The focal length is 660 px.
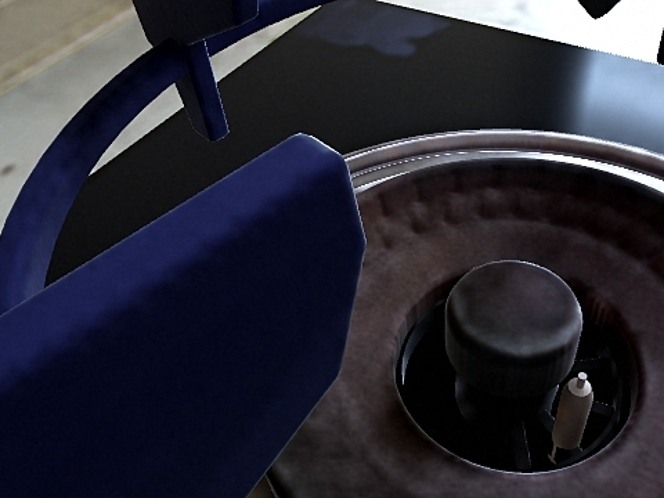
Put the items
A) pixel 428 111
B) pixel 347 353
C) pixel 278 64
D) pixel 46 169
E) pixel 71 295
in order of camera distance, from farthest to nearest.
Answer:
1. pixel 278 64
2. pixel 428 111
3. pixel 347 353
4. pixel 46 169
5. pixel 71 295

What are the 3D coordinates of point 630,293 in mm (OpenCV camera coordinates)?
(71, 11, 155)

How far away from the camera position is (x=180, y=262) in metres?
0.047

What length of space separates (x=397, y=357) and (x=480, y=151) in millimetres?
90

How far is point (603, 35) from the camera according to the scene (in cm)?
28.3

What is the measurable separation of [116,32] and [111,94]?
0.223 meters

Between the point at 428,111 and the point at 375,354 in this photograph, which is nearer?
the point at 375,354

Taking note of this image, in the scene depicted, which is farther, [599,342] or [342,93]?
[342,93]

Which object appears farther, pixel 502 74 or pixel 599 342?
pixel 502 74

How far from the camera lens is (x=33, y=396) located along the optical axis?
0.044 meters

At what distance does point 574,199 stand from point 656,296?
0.110ft

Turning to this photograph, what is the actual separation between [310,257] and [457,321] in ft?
0.278

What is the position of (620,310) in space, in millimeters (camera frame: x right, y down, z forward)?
(68, 15, 153)

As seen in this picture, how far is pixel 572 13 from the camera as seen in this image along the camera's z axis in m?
0.299

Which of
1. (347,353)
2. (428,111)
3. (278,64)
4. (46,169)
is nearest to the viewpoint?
(46,169)

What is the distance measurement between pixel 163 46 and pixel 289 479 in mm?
100

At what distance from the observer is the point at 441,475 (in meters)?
0.131

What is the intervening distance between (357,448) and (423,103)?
0.156m

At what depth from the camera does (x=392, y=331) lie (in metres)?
0.158

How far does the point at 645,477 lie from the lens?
124mm

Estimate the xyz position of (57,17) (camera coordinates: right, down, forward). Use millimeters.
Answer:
(-134, -113, 327)

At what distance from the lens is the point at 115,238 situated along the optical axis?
22.2 centimetres

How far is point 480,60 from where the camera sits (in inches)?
10.58
